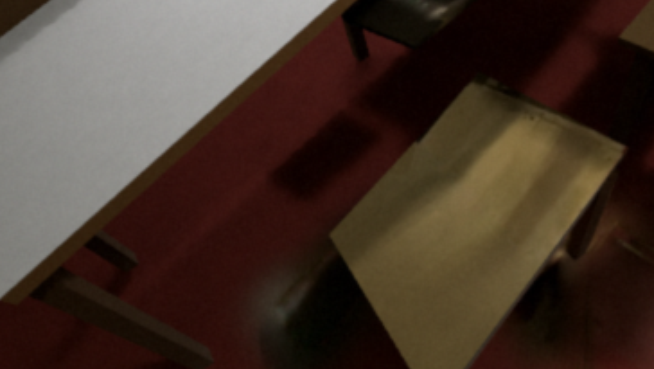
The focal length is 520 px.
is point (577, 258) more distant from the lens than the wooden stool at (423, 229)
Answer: Yes.
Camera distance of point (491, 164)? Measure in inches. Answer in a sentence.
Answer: Point (491, 164) is at a depth of 39.6 inches.
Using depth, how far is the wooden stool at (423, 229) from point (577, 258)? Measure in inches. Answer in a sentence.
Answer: A straight line from the wooden stool at (423, 229) to point (577, 258) would be 21.7 inches long.
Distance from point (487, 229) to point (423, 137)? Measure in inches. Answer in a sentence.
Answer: Point (423, 137) and point (487, 229) sit about 9.5 inches from each other.
